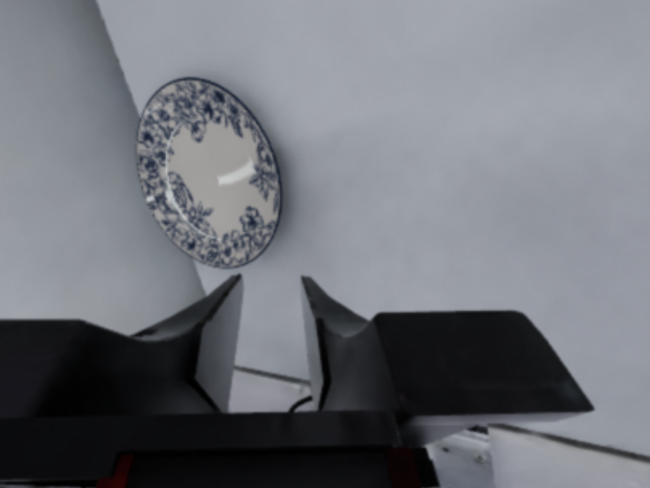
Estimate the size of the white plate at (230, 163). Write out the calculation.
True size: about 21.7 cm
Edges: (164, 85), (252, 260)
Size in pixels = sqrt((252 - 164)^2 + (260 - 85)^2) = 196 px
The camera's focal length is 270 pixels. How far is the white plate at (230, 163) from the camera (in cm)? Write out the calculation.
Depth = focal length * true size / size in pixels = 270 * 21.7 / 196 = 29.9 cm
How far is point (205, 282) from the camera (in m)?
0.430
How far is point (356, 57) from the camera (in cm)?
22.8
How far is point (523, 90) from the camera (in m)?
0.188
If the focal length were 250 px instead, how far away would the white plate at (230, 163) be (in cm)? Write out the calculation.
Depth = focal length * true size / size in pixels = 250 * 21.7 / 196 = 27.7 cm
